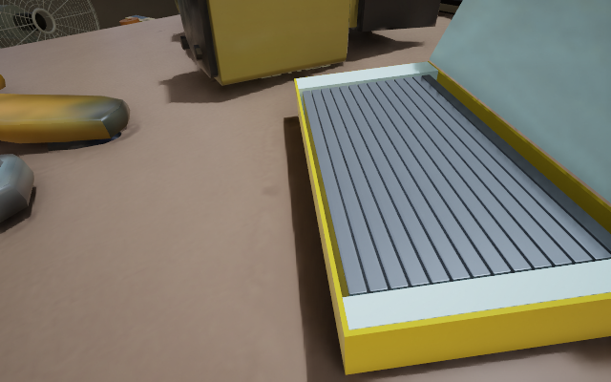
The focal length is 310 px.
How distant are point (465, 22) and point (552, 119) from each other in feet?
0.206

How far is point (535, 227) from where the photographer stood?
6.5 centimetres

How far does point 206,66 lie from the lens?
6.42 inches

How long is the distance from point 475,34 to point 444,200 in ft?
0.260

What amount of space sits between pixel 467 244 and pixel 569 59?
0.061 metres

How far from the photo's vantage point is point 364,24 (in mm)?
190

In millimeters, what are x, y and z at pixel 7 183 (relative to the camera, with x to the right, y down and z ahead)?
(-101, -2, 103)

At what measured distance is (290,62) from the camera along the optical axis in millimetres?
180

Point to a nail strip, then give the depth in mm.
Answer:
(554, 254), 60 mm

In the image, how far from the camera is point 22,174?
11.3cm

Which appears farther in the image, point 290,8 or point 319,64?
point 319,64

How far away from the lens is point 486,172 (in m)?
0.080

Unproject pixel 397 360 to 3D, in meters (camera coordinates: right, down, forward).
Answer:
(0.018, 0.034, 0.061)

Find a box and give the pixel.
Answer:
[584, 315]

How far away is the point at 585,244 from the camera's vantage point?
6.1 centimetres

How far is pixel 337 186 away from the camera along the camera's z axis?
82 mm

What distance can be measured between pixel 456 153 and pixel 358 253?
0.047m

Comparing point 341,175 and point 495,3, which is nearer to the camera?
point 341,175

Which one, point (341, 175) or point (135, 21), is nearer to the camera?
point (341, 175)
